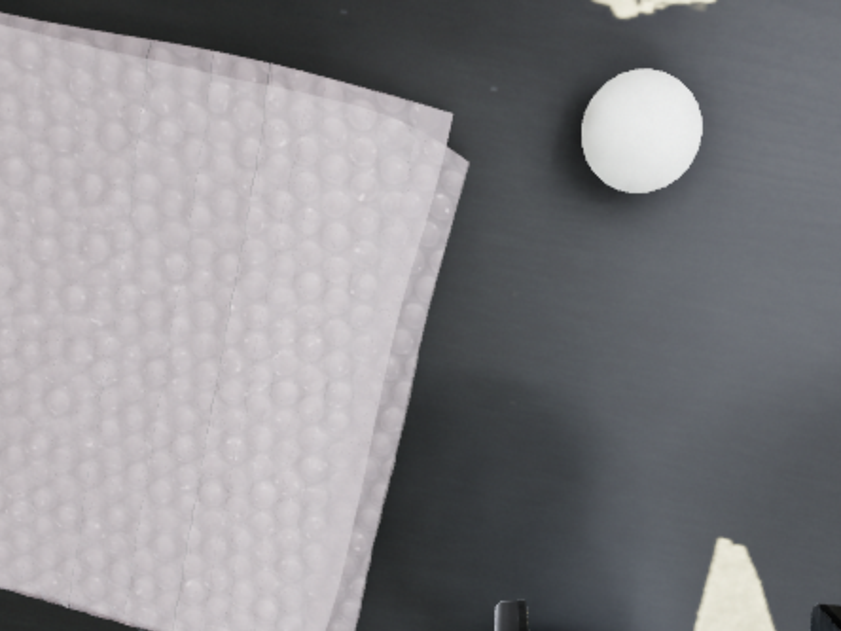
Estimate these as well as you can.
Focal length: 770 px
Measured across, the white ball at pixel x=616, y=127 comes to four centimetres.
